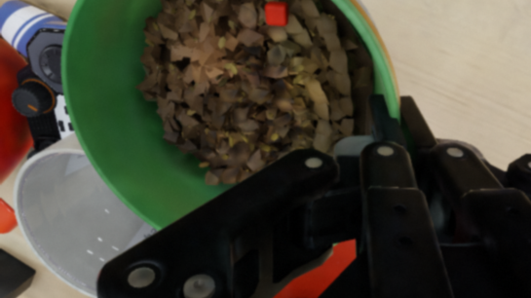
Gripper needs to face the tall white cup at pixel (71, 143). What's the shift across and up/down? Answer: Left: 14.0 cm / down: 4.0 cm.
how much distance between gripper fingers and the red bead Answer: About 5.2 cm.
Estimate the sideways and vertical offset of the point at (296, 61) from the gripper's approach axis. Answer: Left: 3.1 cm / up: 1.4 cm.
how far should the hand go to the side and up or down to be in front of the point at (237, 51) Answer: Left: 5.4 cm / up: 1.5 cm.
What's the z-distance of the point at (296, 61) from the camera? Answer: About 17.9 cm.
